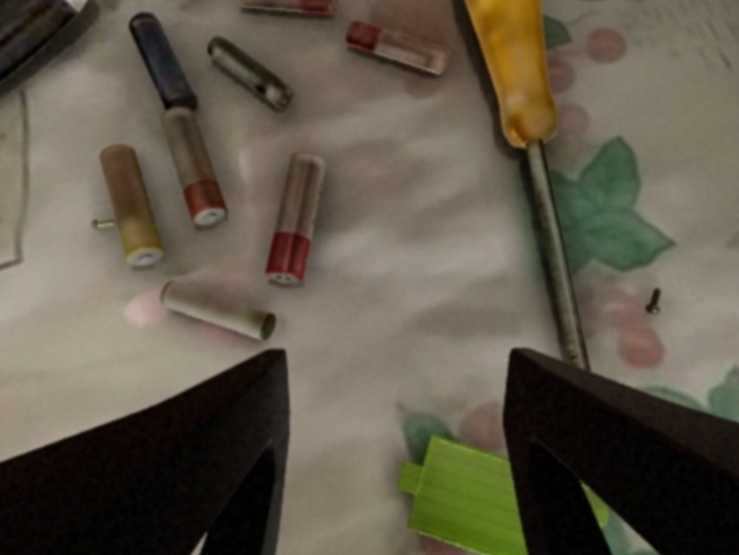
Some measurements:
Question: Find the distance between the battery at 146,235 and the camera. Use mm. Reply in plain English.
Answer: The battery at 146,235 sits about 218 mm away.

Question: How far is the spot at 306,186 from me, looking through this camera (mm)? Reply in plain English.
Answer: It's 215 mm away.

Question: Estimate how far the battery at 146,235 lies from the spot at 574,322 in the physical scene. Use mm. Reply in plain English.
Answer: roughly 157 mm

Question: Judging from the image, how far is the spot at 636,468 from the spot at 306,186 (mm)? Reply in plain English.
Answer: Best guess: 179 mm.

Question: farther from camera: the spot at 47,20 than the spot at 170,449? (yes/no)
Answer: yes

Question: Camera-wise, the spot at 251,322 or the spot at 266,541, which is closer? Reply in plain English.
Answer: The spot at 266,541 is the nearer one.

